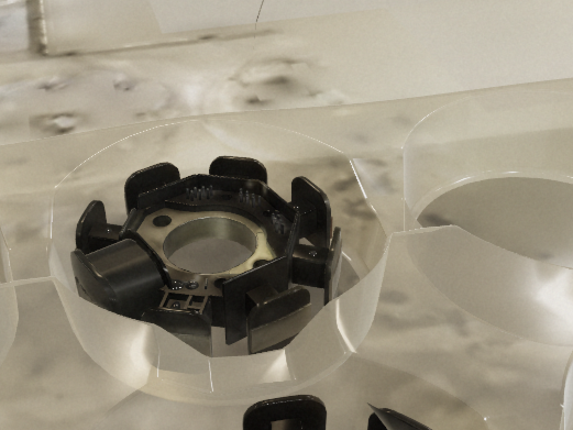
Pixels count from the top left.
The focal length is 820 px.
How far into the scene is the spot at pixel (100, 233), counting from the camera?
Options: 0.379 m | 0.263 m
0.263 m
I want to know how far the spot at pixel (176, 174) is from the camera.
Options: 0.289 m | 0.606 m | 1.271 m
0.289 m
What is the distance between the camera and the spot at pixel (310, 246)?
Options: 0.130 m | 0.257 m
0.257 m
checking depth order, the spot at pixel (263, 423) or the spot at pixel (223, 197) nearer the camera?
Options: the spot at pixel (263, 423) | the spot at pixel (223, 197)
the spot at pixel (263, 423)
